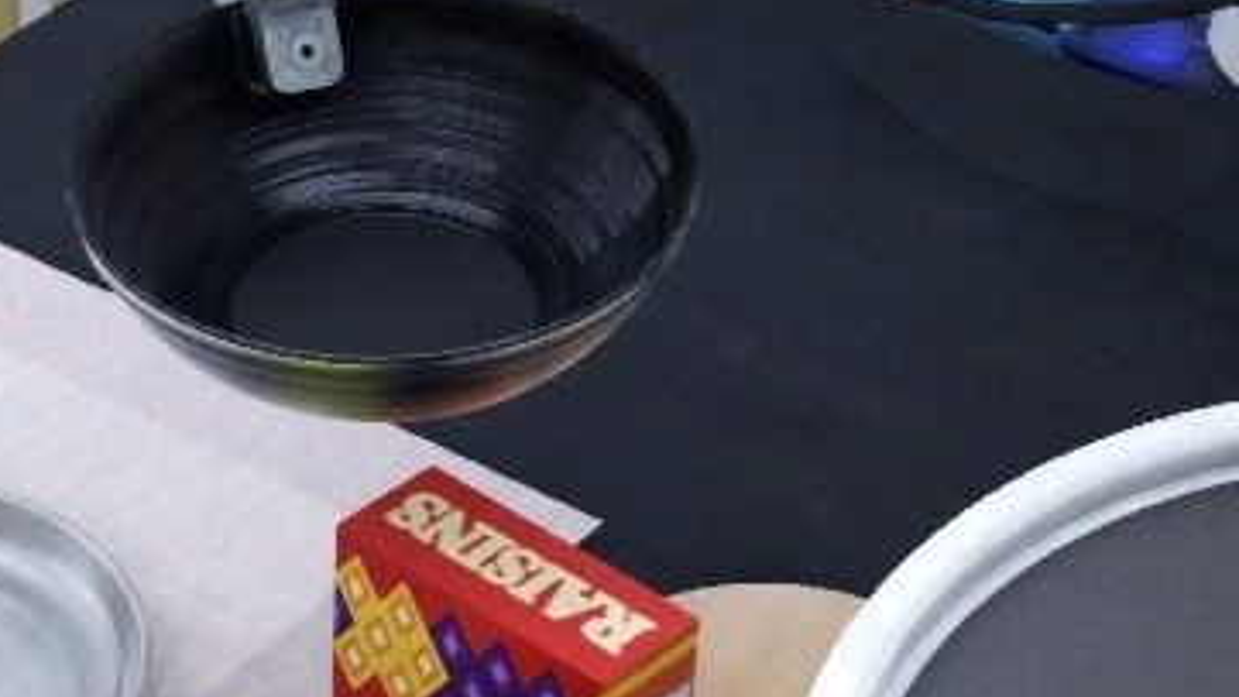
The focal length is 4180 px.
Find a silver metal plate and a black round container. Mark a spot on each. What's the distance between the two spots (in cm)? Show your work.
Silver metal plate: pixel (1, 647), depth ≈ 114.6 cm
Black round container: pixel (279, 224), depth ≈ 96.6 cm
Difference across the image ≈ 12.8 cm
Depth difference = 114.6 − 96.6 = 18.0 cm
Straight-line distance = √(difference across the image² + depth difference²) = √(12.8² + 18.0²) = 22.1 cm
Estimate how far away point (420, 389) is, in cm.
87.3
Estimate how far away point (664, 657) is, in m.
0.96
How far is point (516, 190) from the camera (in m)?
0.96
